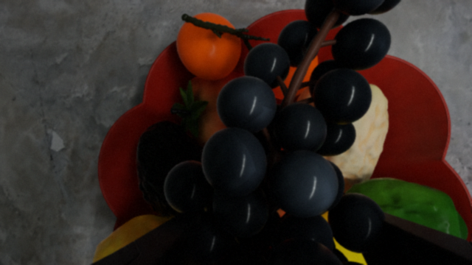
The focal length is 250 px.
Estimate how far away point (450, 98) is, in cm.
21.0
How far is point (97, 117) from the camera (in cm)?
24.3
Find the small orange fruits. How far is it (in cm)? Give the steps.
Location: (220, 53)
Endpoints: (202, 78), (229, 21)
Span in the image = sqrt((229 - 202)^2 + (78 - 21)^2) = 63 px
True span: about 4.1 cm
Depth = focal length * true span / span in the image = 250 * 4.1 / 63 = 16.3 cm
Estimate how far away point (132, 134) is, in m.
0.196
